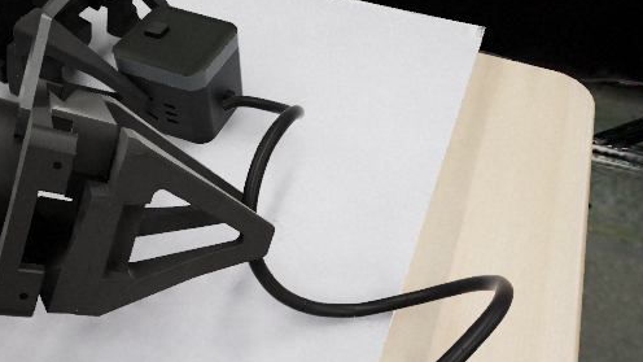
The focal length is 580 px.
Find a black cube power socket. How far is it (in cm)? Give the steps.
Position in the image: (178, 47)
Opposite edges: (112, 55), (242, 90)
Size in pixels = √((242 − 112)² + (90 − 55)²) = 135 px
Real size ≈ 8.5 cm
Depth = focal length × real size / size in pixels = 580 × 8.5 / 135 = 36.5 cm
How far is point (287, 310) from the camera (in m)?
0.304
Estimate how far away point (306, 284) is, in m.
0.315
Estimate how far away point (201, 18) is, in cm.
37.0
